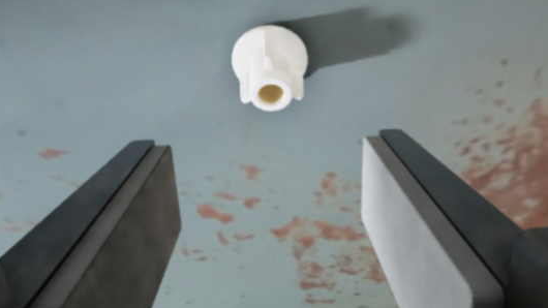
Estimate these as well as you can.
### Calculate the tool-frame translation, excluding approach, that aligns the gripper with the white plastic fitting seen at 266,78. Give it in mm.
Left 1 mm / up 12 mm.

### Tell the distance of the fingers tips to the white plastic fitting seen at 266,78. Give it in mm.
49 mm.

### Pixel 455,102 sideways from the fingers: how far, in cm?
Right 6.7 cm.

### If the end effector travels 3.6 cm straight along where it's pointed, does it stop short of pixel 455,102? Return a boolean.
True

